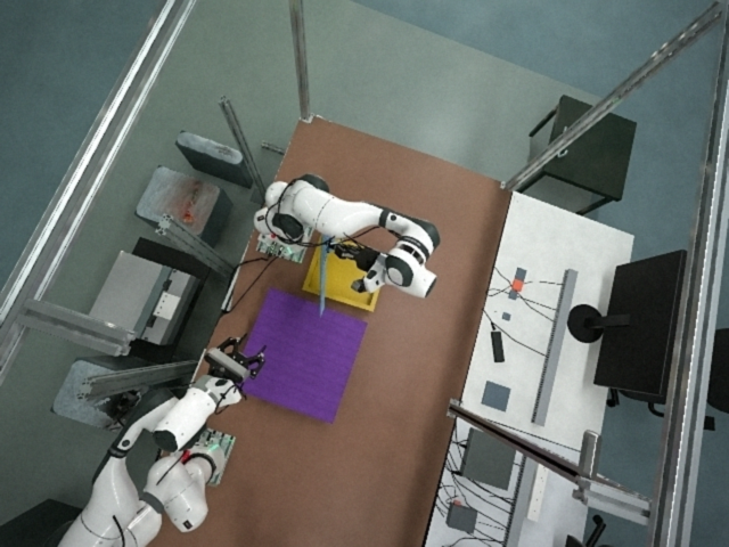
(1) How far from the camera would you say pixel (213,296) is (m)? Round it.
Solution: 2.4
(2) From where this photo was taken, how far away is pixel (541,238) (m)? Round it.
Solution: 2.0
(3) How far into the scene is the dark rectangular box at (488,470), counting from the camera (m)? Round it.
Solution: 1.7
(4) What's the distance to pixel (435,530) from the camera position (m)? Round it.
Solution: 1.7
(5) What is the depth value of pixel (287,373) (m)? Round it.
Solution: 1.6
